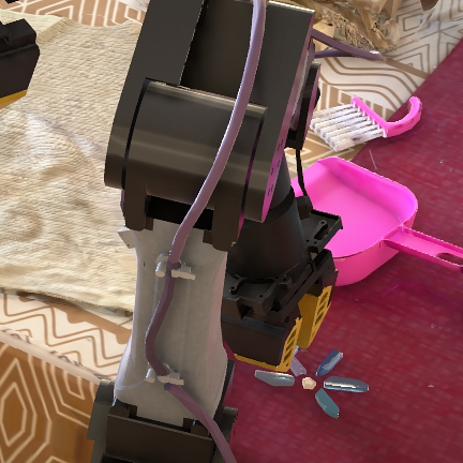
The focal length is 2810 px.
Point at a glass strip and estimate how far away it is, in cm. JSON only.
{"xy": [289, 382], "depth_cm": 199.2}
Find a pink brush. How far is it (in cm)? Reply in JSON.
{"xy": [330, 125], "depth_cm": 224.8}
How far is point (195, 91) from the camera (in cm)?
155.7
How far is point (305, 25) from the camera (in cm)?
156.1
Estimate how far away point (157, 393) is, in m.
1.700
